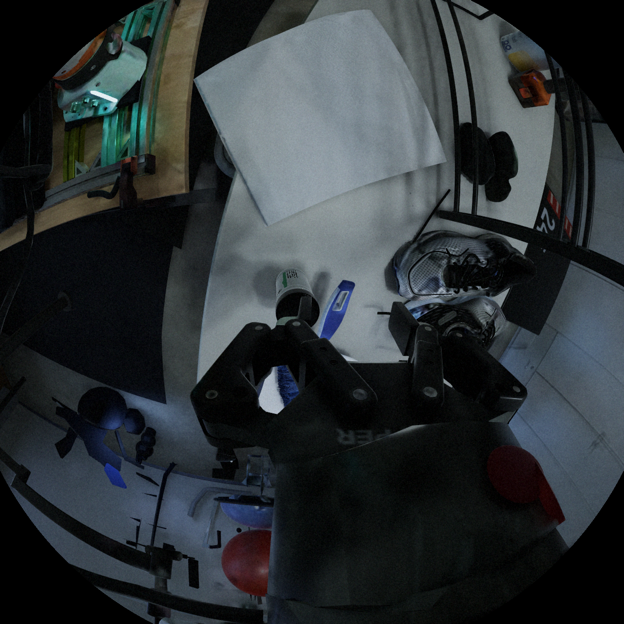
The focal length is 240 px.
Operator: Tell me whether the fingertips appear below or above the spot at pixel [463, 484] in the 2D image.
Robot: The fingertips appear above the spot at pixel [463, 484] in the 2D image.
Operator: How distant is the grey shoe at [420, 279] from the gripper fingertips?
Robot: Something like 21.2 cm.
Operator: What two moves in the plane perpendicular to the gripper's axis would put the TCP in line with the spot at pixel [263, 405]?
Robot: To center the spot at pixel [263, 405] on the tool axis, the gripper moves 12.7 cm to the left and 29.5 cm down.
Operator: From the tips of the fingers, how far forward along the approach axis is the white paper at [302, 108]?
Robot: Around 18.5 cm to go.
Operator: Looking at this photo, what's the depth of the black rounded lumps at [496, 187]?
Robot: Its depth is about 29.9 cm.
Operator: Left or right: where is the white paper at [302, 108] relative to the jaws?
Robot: Looks like left.
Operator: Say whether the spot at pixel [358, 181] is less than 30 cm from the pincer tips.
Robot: Yes
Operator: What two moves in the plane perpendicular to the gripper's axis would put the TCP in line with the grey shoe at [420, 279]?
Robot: It's 13.2 cm to the right and 2.8 cm down in the gripper's frame.
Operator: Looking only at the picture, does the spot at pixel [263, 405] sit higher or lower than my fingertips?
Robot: The spot at pixel [263, 405] is lower in the picture.
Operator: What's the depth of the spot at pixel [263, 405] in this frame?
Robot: Its depth is about 45.5 cm.
